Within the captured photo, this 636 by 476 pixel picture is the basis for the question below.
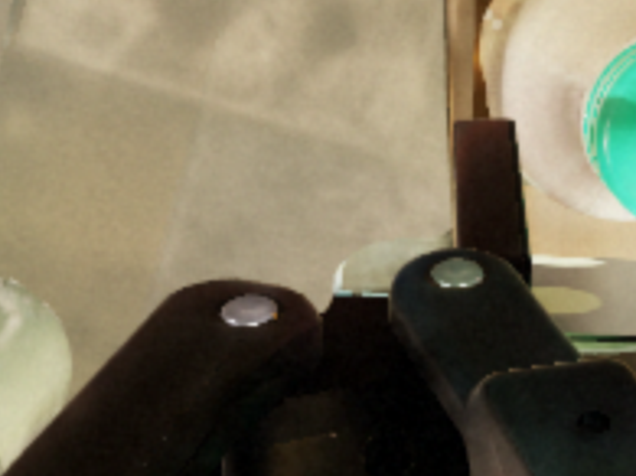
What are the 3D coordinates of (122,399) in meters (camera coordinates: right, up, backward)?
(-0.015, -0.012, -0.106)

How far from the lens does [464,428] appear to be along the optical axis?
0.10 meters

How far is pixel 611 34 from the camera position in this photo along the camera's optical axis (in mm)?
209

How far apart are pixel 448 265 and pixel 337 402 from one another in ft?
0.05

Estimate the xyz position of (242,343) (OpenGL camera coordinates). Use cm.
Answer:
(-0.6, -0.9, -11.3)

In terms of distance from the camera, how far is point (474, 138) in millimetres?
155

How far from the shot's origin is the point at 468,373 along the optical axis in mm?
106

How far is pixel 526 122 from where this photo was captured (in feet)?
0.74

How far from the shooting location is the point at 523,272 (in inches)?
5.07

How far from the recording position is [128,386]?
0.11 metres

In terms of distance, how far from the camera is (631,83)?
0.17 metres

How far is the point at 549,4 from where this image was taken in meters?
0.22

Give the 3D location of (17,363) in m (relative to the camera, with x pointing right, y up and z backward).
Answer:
(-0.067, -0.028, -0.322)
